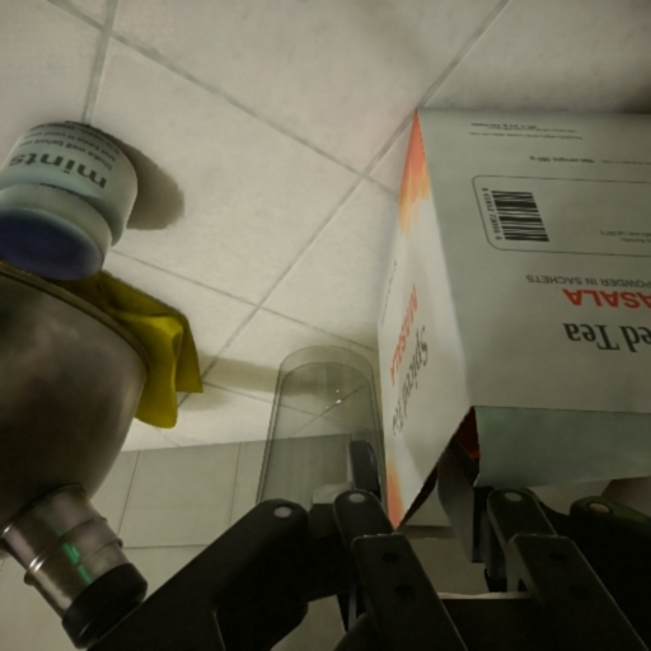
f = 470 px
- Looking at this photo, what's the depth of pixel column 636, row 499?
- Approx. 7.4 inches.
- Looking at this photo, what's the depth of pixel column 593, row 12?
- Approx. 6.0 inches.
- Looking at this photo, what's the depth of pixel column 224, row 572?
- Approx. 3.6 inches.
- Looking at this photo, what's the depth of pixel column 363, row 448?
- Approx. 6.1 inches.
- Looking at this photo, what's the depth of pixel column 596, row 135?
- Approx. 6.7 inches.
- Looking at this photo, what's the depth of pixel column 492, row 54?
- Approx. 6.5 inches.
